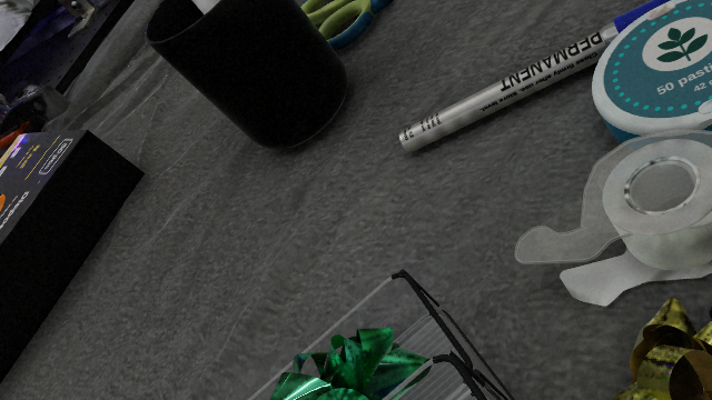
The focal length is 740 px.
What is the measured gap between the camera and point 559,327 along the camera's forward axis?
0.278m

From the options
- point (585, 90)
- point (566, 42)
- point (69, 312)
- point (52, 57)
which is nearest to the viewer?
point (585, 90)

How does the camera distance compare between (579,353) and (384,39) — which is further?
(384,39)

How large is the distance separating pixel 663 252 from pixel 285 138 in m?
0.252

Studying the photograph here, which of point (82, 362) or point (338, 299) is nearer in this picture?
point (338, 299)

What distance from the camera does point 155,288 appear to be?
0.461 m

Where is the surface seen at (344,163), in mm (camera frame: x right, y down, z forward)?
(-7, -21, 421)

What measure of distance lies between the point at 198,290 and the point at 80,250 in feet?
0.509

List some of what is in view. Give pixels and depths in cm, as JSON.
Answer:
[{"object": "small clear tape roll", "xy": [643, 173], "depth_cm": 26.9}, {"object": "blue capped marker", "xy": [544, 70], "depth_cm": 35.3}, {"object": "black mug", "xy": [251, 80], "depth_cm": 42.0}]

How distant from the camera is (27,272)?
1.685 ft

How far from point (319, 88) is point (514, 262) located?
7.23 inches

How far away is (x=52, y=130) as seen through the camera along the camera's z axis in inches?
29.29

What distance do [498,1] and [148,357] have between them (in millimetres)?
290

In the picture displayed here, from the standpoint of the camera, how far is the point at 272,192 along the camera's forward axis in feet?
1.485

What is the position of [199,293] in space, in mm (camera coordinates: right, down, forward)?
(-91, 55, 429)

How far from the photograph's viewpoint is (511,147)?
0.354 metres

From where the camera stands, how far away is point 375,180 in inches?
15.59

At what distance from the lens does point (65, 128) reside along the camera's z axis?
2.413 feet
